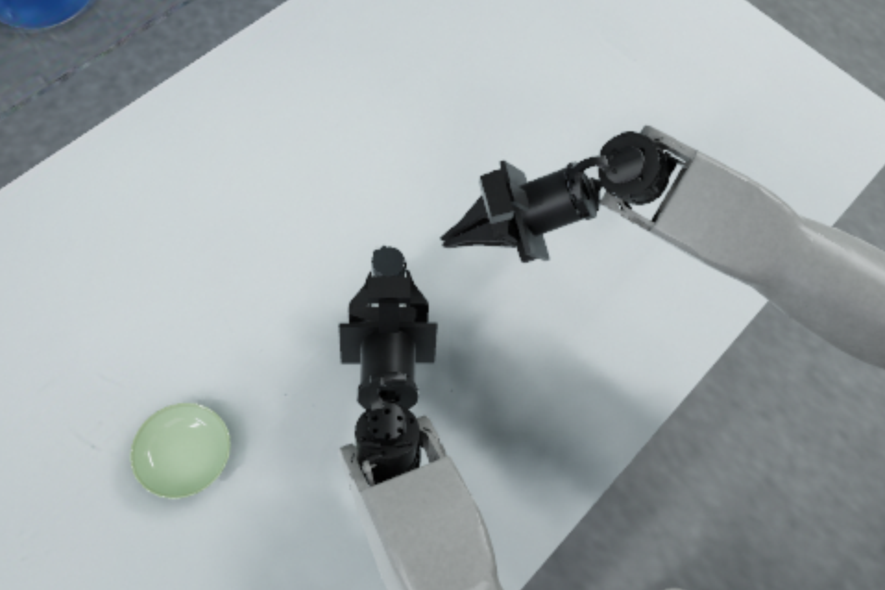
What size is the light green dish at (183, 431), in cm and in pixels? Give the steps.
Actual size ≈ 9.9 cm
Edges: (148, 418), (212, 482)
Size in the image = √((212 - 148)² + (482 - 418)²) = 91 px
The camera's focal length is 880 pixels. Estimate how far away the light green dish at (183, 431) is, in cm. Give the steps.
Depth = focal length × actual size / size in the image = 880 × 9.9 / 91 = 95.7 cm
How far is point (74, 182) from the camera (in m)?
1.07
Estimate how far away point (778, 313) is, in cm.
199.9
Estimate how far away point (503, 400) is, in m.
1.00
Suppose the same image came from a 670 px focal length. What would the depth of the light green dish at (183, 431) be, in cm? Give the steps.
Depth = focal length × actual size / size in the image = 670 × 9.9 / 91 = 72.9 cm
